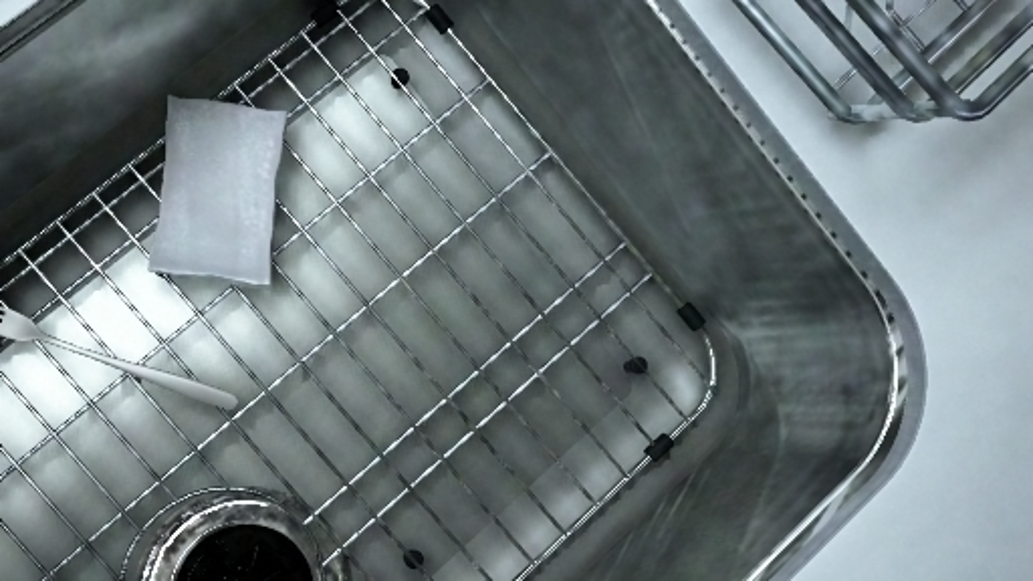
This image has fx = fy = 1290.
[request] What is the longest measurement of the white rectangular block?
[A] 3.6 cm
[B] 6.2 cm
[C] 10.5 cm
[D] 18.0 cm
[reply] [C]
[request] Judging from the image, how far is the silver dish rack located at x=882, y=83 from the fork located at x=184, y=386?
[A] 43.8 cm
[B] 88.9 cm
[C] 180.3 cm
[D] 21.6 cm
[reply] [A]
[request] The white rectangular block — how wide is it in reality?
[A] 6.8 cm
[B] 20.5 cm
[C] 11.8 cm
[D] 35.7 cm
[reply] [A]
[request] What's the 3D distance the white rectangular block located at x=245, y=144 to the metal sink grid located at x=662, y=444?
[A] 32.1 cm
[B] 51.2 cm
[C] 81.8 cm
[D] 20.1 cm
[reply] [A]
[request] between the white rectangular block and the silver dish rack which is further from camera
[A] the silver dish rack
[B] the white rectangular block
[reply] [B]
